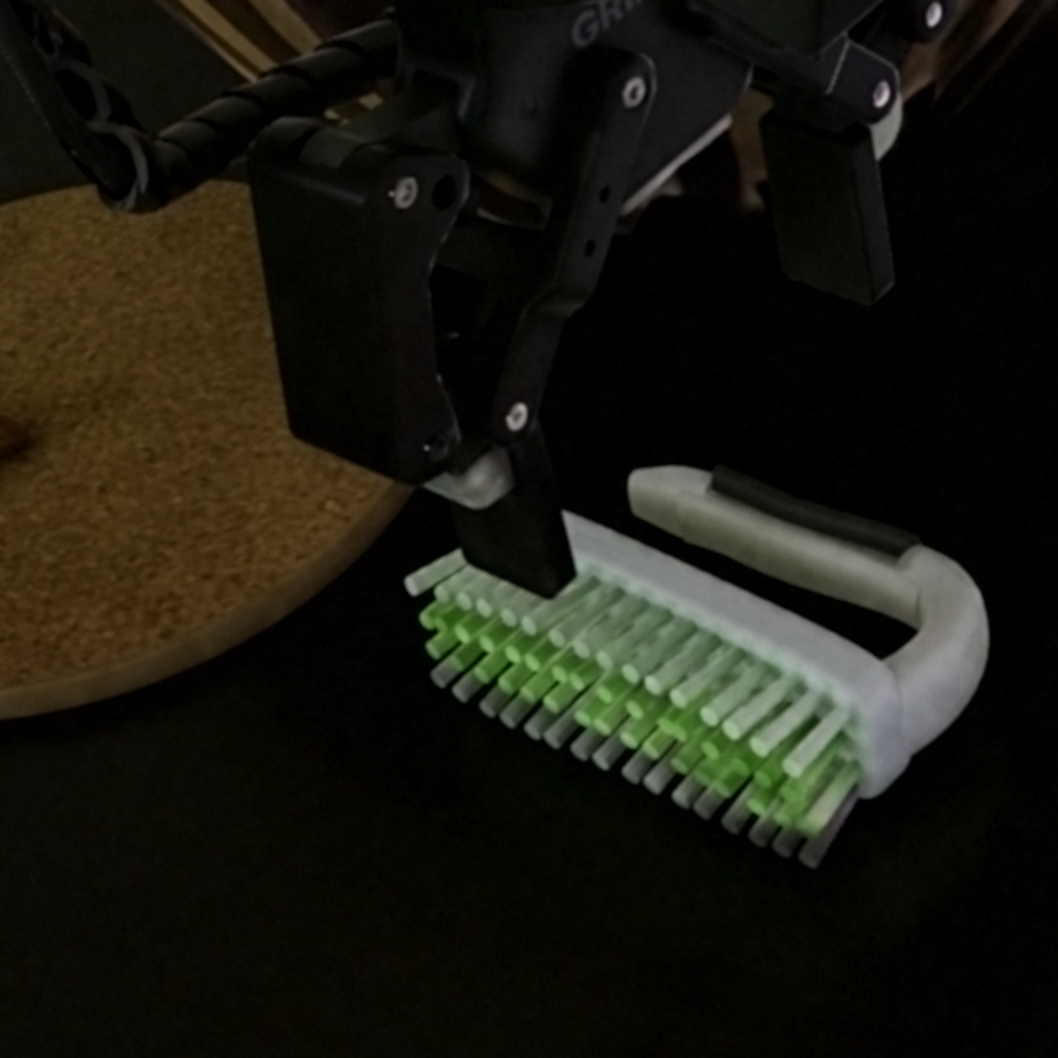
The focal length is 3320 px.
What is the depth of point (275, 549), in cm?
70.2
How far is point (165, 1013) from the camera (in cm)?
61.6
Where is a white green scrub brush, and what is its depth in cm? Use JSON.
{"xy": [838, 712], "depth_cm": 59.8}
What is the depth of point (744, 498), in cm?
65.9
